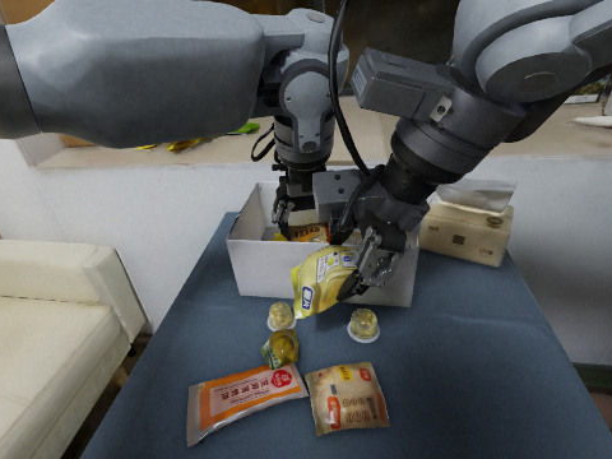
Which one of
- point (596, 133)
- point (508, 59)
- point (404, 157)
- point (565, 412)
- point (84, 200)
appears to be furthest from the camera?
point (84, 200)

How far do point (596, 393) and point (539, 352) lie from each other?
2.413 feet

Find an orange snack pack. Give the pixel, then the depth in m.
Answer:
(273, 386), 0.425 m

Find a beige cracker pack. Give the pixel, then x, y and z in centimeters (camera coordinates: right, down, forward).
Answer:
(349, 400), at (5.1, 20.8, 41.0)

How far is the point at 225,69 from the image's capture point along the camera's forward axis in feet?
0.864

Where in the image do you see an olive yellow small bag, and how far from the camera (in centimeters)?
(281, 342), 46.0 centimeters

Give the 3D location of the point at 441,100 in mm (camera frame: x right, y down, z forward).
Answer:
(94, -91, 243)

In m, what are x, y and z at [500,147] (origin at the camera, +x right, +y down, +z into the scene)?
(0.398, -0.171, 0.728)

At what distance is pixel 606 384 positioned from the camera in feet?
3.310

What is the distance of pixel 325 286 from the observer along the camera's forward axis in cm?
39.2

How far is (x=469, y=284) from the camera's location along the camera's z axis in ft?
1.901

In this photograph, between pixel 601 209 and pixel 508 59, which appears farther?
pixel 601 209

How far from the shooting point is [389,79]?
23.0 cm

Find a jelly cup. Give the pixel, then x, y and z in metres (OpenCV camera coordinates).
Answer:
[364,318], at (0.081, 0.128, 0.491)

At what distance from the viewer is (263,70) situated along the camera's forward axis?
30.3cm

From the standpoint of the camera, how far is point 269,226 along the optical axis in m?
0.753

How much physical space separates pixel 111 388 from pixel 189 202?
0.740 meters

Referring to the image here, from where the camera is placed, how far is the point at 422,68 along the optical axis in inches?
9.89

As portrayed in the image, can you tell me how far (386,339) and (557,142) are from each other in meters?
0.569

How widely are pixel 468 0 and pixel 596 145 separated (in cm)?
66.3

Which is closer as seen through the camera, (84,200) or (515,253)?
(515,253)
